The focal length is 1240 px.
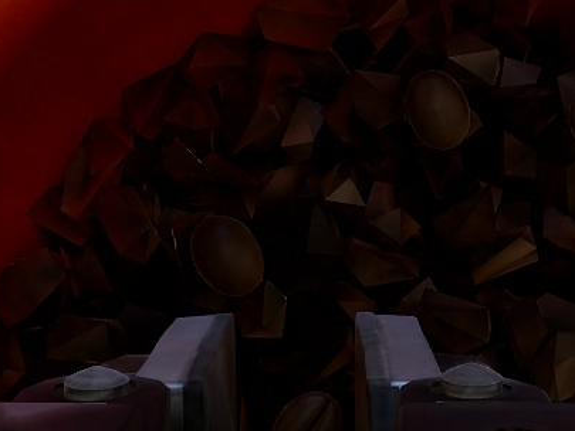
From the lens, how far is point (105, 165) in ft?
0.49

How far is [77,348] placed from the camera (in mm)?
148

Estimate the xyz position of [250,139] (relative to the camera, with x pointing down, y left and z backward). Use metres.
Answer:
(-0.009, 0.004, -0.147)

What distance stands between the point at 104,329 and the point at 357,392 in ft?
0.11

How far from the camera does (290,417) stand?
143mm

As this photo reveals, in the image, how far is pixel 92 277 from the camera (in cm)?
15.4

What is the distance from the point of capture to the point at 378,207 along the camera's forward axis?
0.15 m

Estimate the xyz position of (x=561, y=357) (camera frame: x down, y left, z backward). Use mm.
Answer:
(17, -33, -149)

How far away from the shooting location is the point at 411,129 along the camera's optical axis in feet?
0.53

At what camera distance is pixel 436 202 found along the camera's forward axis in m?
0.16

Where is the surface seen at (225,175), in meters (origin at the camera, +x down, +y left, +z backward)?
(-0.005, 0.007, -0.147)

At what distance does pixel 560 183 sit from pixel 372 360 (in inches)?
2.09

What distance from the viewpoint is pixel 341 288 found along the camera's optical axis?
0.16 m

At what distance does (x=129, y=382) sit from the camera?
9.9 centimetres
